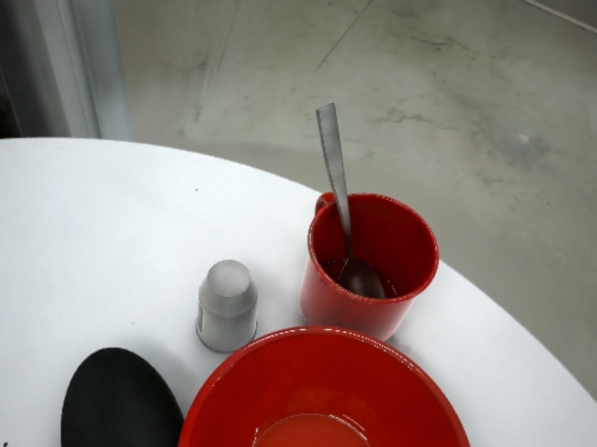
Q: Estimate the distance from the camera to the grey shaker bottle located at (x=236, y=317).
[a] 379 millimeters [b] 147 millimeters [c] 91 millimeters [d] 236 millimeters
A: a
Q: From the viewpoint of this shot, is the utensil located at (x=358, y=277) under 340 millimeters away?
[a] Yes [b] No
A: b
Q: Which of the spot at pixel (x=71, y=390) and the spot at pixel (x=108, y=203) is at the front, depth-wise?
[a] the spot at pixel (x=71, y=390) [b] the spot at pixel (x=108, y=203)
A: a
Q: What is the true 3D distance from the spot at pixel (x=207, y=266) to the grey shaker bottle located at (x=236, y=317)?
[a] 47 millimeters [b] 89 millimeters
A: b
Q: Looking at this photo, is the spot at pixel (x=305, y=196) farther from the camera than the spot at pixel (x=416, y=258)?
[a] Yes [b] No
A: a
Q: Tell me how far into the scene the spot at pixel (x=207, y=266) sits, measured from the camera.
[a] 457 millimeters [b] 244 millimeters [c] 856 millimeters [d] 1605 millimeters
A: a
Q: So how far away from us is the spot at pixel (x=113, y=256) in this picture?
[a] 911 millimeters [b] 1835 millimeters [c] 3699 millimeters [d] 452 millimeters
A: d
